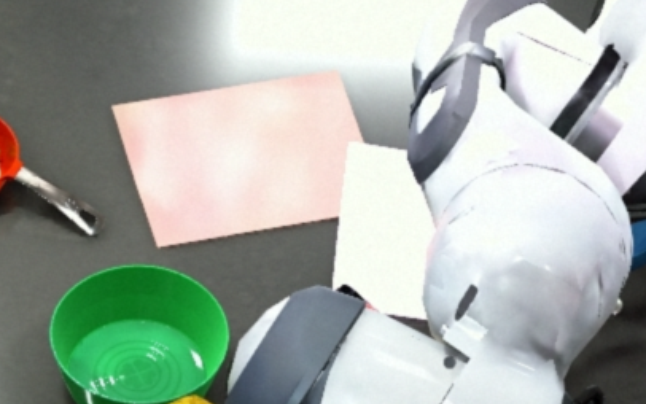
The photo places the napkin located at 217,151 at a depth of 288cm.
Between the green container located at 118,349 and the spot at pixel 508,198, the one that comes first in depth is the spot at pixel 508,198.
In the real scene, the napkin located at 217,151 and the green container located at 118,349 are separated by 20cm, point to point.
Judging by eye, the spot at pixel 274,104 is 291cm from the camera.
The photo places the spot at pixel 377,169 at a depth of 287cm.
